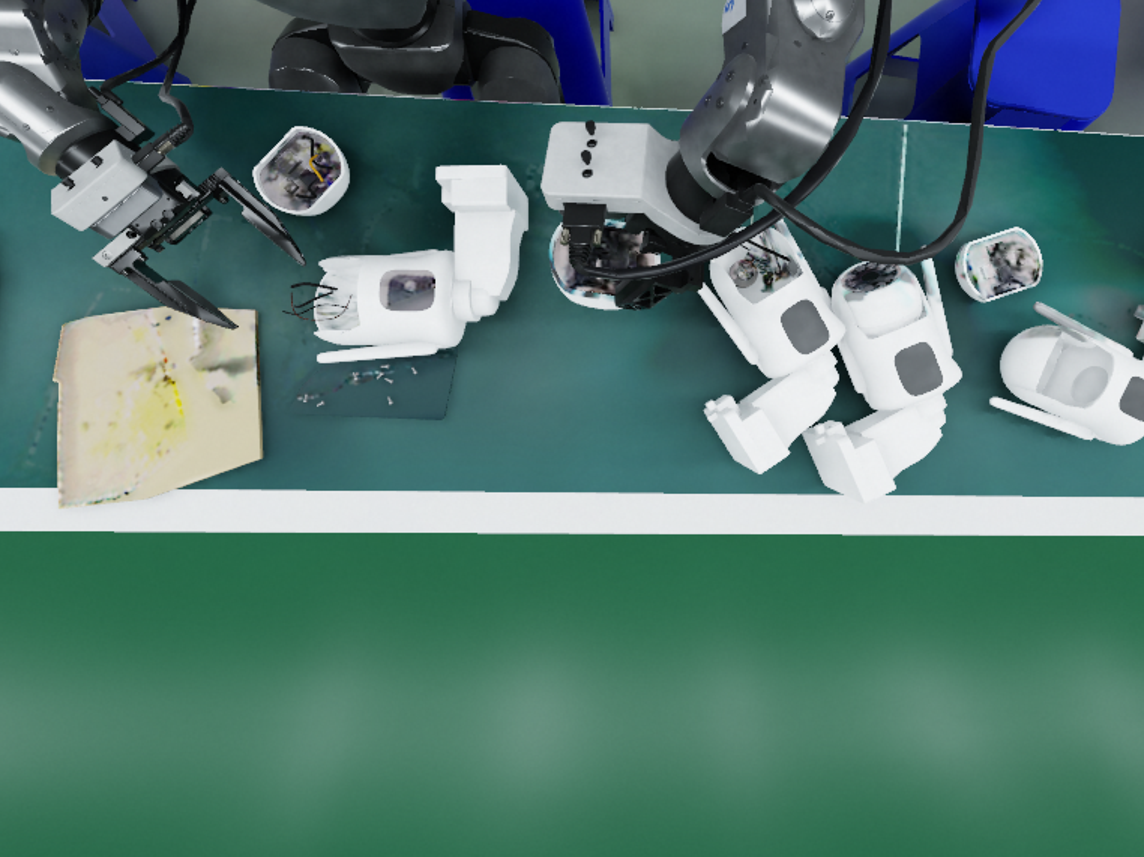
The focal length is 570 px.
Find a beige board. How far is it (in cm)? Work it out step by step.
Position in the image: (123, 443)
Opposite edges: (58, 410), (260, 400)
Apparent span = √((260 − 58)² + (410 − 400)²) = 202 px
Physical span ≈ 18.1 cm
Depth = focal length × physical span ÷ apparent span = 570 × 18.1 ÷ 202 = 51.1 cm
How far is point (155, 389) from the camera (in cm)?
53.3
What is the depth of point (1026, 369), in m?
0.531
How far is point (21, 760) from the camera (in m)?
0.518
